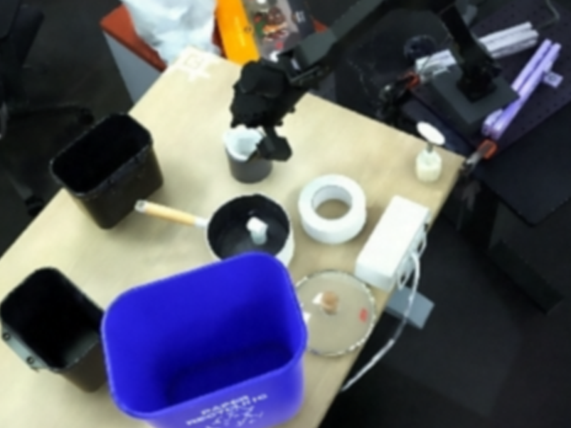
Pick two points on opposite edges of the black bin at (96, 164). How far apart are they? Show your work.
Real span ≈ 19.6 cm
Opposite edges: (74, 200), (151, 136)
Span in pixels = √((151 - 74)² + (200 - 136)²) = 100 px
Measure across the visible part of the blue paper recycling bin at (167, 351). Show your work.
Real span ≈ 29.1 cm
Opposite edges: (109, 387), (306, 326)
Span in pixels = √((306 - 109)² + (387 - 326)²) = 206 px
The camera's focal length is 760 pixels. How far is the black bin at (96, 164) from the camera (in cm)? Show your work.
Distance from the camera = focal length × real span / span in pixels = 760 × 19.6 / 100 = 149.0 cm
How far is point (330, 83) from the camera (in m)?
2.286
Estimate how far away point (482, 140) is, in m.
1.654
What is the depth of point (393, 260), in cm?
142.6
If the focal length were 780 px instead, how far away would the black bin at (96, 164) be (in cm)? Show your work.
Distance from the camera = focal length × real span / span in pixels = 780 × 19.6 / 100 = 152.9 cm
